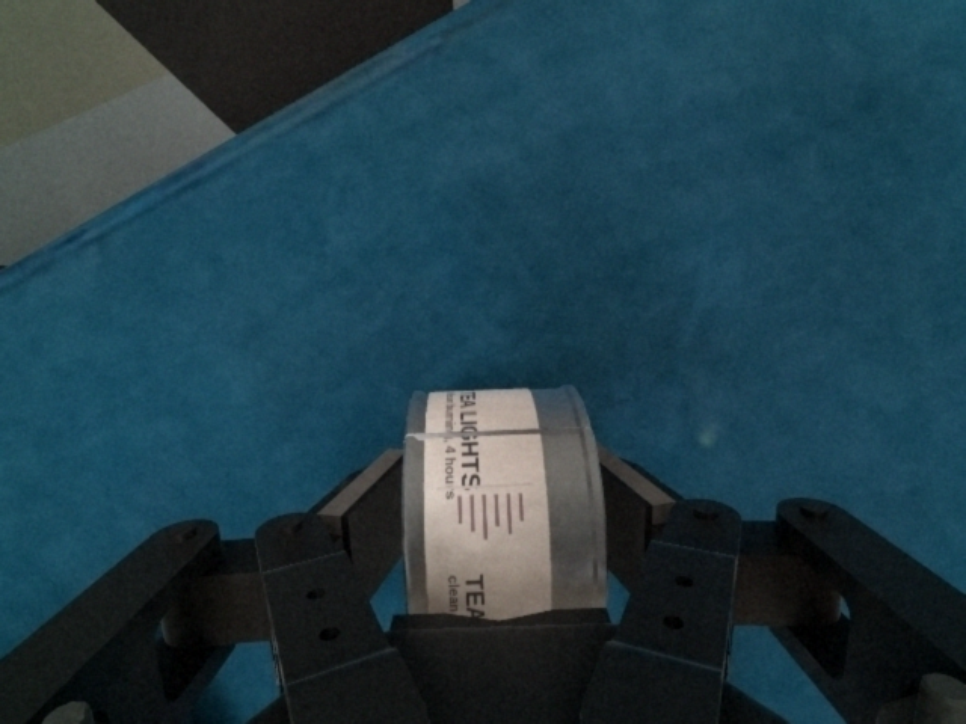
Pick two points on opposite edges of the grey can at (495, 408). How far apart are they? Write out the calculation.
Physical span ≈ 3.6 cm
Endpoints: (407, 414), (584, 404)
Span in pixels = √((584 - 407)² + (414 - 404)²) = 177 px
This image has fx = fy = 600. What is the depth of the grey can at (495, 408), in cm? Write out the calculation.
Distance = focal length × physical span / span in pixels = 600 × 3.6 / 177 = 12.2 cm
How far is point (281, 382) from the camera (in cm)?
18.1
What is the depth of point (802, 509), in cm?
10.6
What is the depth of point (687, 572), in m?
0.083
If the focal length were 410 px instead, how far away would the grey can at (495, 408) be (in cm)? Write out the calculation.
Distance = focal length × physical span / span in pixels = 410 × 3.6 / 177 = 8.3 cm
